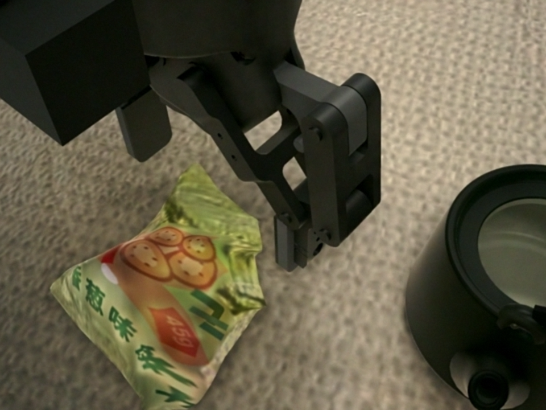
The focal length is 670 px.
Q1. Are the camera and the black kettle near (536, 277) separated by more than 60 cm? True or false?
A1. False

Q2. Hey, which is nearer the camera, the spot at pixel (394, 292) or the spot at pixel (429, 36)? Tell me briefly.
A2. The spot at pixel (394, 292), it seems.

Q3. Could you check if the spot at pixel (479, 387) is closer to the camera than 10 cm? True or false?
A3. False

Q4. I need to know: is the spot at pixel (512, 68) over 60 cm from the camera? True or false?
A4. False

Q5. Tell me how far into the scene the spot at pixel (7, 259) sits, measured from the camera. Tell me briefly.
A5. 31.3 cm from the camera.

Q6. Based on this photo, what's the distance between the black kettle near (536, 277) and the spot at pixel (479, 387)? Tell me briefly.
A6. ~8.0 cm

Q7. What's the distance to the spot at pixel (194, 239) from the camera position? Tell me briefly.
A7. Roughly 27.8 cm.

